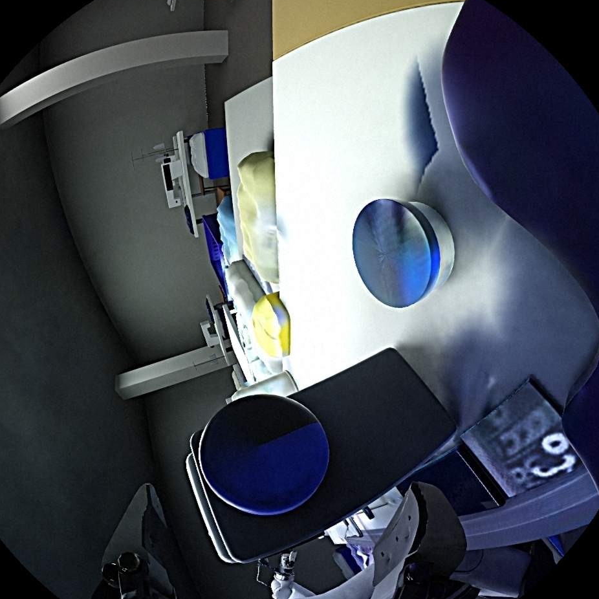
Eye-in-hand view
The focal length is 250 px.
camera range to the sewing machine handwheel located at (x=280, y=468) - 10.7 centimetres
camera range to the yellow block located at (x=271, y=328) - 48.2 centimetres
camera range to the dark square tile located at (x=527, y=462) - 9.9 centimetres
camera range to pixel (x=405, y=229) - 14.1 centimetres
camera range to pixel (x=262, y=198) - 39.3 centimetres
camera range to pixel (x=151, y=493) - 7.3 centimetres
